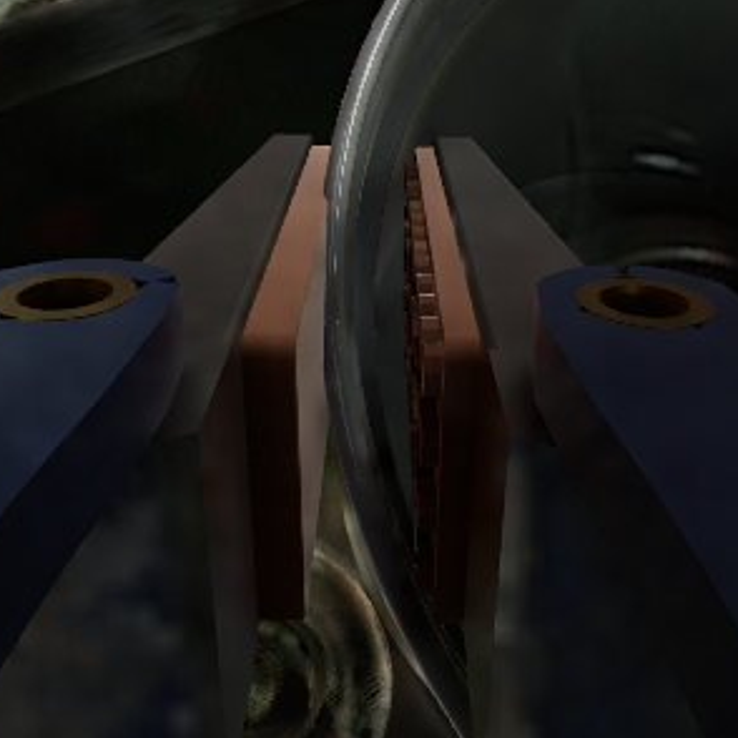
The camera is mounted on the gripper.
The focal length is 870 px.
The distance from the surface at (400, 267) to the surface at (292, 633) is 0.19 meters.
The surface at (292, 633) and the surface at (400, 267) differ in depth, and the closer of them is the surface at (400, 267).
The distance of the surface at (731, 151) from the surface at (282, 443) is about 0.14 meters.
